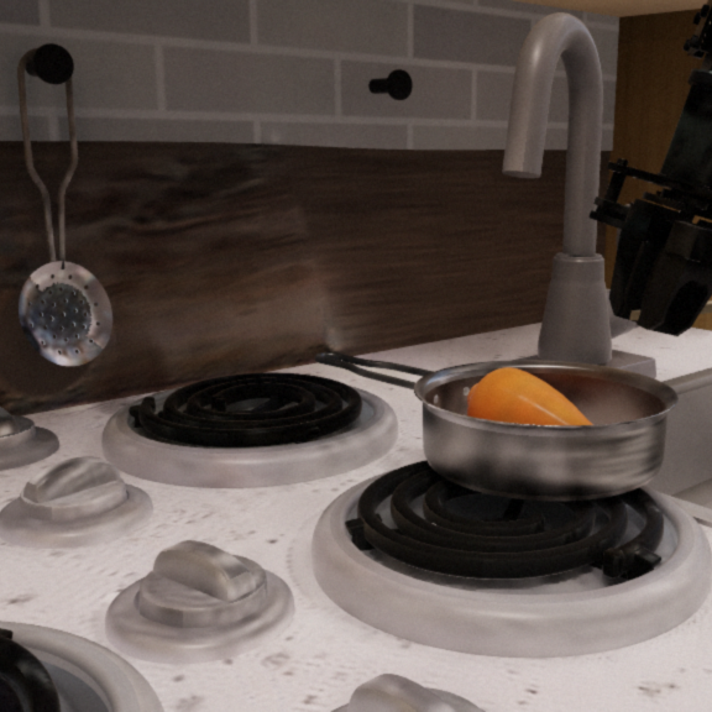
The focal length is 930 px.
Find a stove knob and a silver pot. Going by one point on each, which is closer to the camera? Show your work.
Stove knob: at (224, 592), depth ≈ 26.1 cm
Silver pot: at (509, 455), depth ≈ 30.8 cm
Comparison: 26.1 < 30.8
Answer: stove knob
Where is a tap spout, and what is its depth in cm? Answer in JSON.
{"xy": [529, 147], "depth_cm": 44.4}
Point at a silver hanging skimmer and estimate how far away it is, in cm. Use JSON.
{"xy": [56, 267], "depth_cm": 45.6}
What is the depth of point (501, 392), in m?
0.342
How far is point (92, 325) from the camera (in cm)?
47.3
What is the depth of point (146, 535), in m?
0.331
